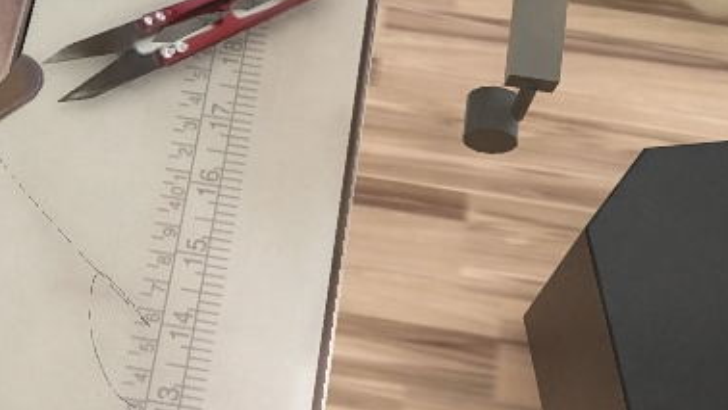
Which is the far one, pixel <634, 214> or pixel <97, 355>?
pixel <634, 214>

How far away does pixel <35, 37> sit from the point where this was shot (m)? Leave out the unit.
0.471

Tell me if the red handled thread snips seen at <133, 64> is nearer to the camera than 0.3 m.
No.

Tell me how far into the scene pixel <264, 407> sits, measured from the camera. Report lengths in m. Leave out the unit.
0.429

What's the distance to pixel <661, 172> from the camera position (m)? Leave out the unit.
1.086

